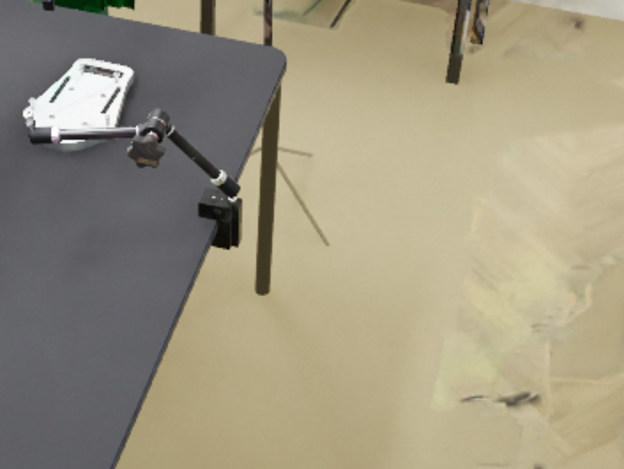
Of the two, the spot at (119,177) and the spot at (43,353), which is closest to the camera? Answer: The spot at (43,353)
Of the two, the spot at (2,2) and the spot at (124,250), which is closest to the camera? Answer: The spot at (124,250)
Of the two, the spot at (140,133) and the spot at (52,87), which is closest to the camera? Answer: The spot at (140,133)
Range to the spot at (147,192)? Roughly is fine. Answer: Around 8 feet
